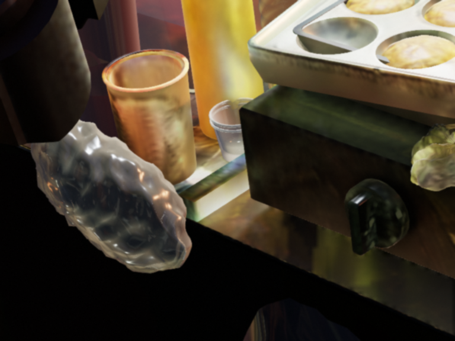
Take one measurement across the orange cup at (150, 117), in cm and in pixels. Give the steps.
Real span ≈ 6.5 cm
Edges: (114, 120), (191, 114)
Span in the image = √((191 - 114)² + (120 - 114)²) = 77 px
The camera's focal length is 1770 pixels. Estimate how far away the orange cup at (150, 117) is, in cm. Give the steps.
Distance = focal length · real span / span in the image = 1770 · 6.5 / 77 = 149.4 cm
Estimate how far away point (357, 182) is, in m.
1.32
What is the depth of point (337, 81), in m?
1.32
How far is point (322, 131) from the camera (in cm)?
133.4
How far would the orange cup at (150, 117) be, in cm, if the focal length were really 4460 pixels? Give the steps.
Distance = focal length · real span / span in the image = 4460 · 6.5 / 77 = 376.5 cm
